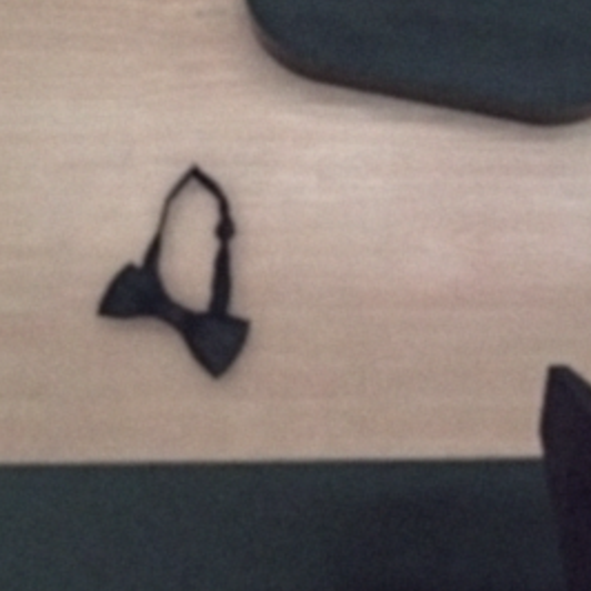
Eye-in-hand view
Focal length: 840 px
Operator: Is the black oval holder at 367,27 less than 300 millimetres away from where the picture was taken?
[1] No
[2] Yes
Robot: 1
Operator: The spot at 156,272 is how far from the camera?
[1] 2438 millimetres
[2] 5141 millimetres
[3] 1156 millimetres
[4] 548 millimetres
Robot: 4
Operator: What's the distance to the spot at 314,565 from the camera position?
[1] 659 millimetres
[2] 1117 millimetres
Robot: 2
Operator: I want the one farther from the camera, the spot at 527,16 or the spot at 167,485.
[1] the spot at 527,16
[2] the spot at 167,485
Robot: 2
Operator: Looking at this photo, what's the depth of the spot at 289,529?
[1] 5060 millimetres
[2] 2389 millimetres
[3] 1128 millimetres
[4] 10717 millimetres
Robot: 3
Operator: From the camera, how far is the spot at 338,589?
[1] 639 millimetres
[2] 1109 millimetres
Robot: 2
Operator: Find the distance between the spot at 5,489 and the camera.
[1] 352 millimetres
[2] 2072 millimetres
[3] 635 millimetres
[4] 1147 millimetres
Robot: 4
